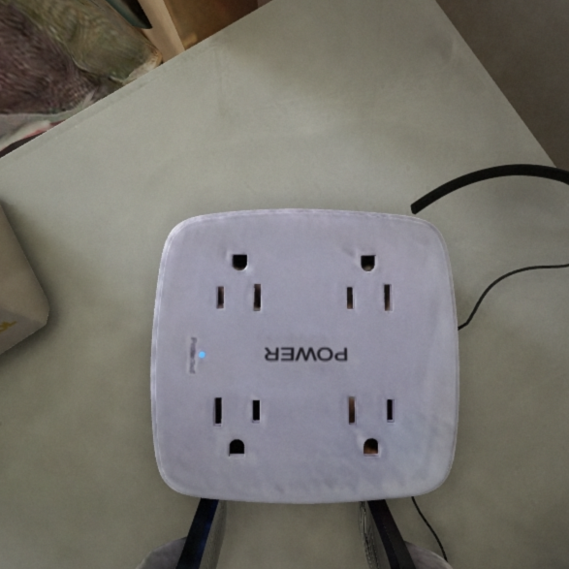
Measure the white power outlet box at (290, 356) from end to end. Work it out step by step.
Actual size: about 10.4 cm
Edges: (151, 356), (458, 356)
Size in pixels = 458 - 151 = 307 px
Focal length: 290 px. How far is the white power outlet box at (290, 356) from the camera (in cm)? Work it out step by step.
Distance from the camera = focal length * actual size / size in pixels = 290 * 10.4 / 307 = 9.8 cm
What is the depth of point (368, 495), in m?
0.10
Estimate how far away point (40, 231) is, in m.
0.14
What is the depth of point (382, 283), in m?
0.10
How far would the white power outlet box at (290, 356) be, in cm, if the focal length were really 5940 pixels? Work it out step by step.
Distance from the camera = focal length * actual size / size in pixels = 5940 * 10.4 / 307 = 201.2 cm
